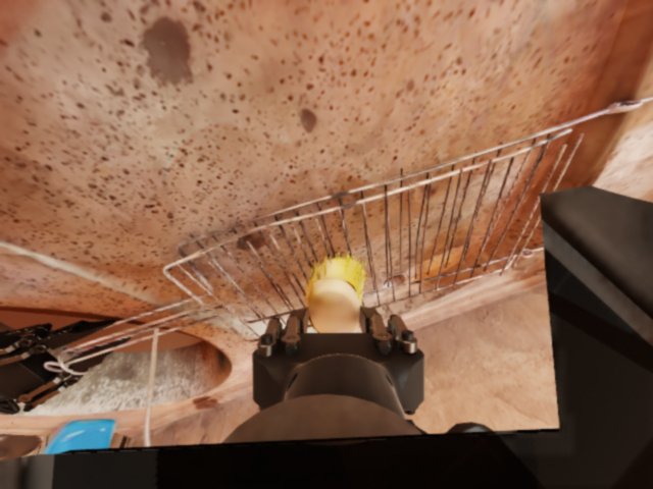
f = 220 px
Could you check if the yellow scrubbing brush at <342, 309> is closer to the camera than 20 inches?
yep
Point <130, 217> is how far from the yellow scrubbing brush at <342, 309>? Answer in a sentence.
A string stretched from the yellow scrubbing brush at <342, 309> to point <130, 217> would measure 7.7 inches.
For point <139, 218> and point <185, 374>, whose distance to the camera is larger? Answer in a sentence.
Comparing point <185, 374> and point <139, 218>, the more distant object is point <185, 374>.
